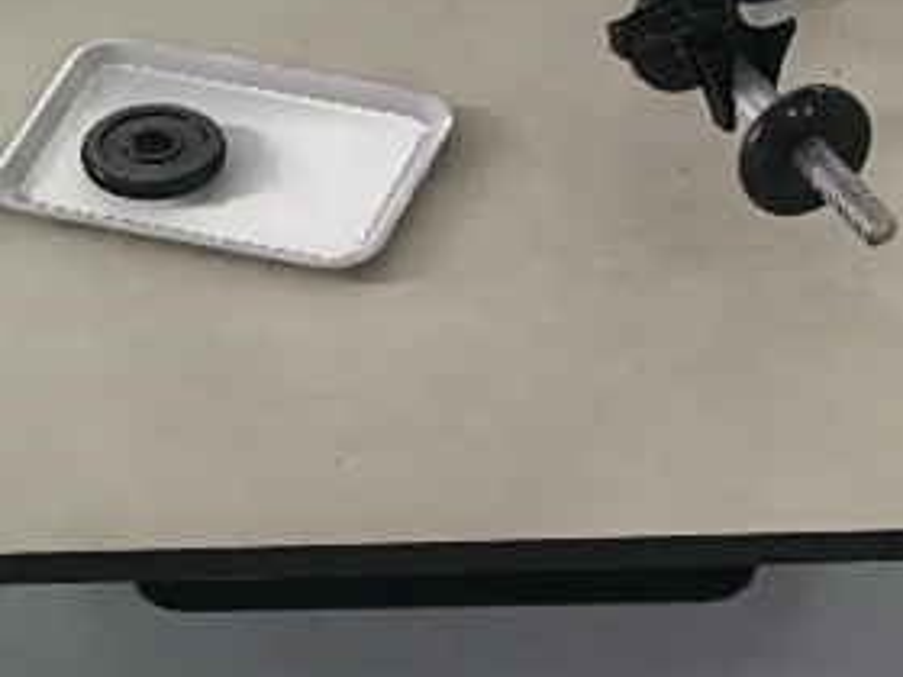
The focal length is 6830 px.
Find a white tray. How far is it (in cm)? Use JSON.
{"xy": [327, 166], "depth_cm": 441.4}
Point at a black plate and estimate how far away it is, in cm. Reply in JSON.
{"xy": [762, 159], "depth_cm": 429.1}
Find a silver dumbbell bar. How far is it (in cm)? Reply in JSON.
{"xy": [849, 191], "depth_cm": 426.6}
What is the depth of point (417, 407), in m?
4.226
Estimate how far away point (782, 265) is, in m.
4.351
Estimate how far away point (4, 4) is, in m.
4.554
